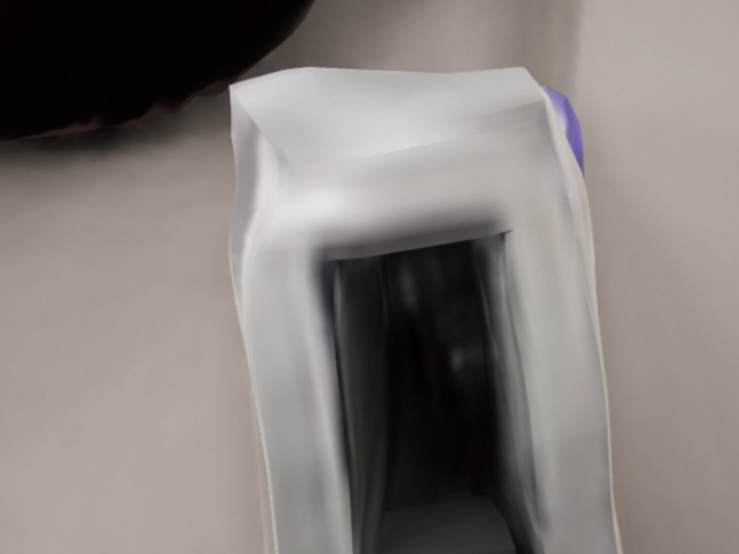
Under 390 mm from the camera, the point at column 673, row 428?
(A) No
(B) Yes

(B) Yes

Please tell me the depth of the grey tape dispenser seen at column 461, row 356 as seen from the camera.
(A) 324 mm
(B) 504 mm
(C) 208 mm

(C) 208 mm

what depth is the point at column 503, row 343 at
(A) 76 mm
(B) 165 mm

(B) 165 mm

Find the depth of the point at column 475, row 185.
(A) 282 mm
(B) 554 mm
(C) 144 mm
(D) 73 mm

(C) 144 mm

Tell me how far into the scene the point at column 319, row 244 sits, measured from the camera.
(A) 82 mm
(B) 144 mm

(B) 144 mm

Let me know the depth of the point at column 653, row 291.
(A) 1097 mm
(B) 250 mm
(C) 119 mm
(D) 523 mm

(B) 250 mm

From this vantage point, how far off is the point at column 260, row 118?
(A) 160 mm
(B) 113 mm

(A) 160 mm

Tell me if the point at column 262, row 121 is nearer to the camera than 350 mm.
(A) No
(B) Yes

(B) Yes

